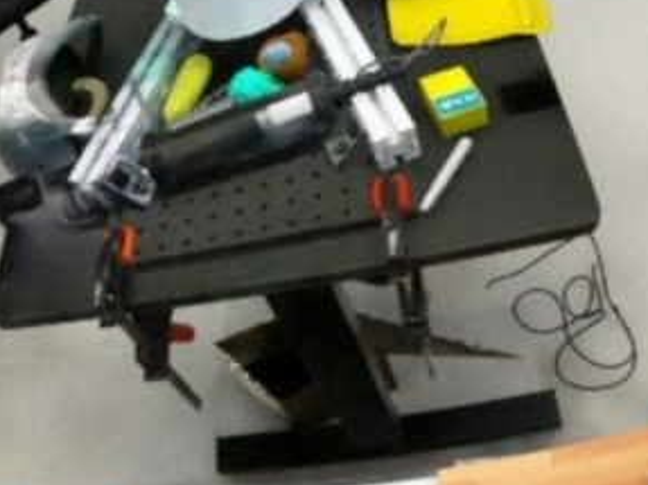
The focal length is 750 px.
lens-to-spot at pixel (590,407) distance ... 4.0 ft
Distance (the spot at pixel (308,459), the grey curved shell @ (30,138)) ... 2.5 ft
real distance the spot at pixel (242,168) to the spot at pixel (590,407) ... 2.7 ft
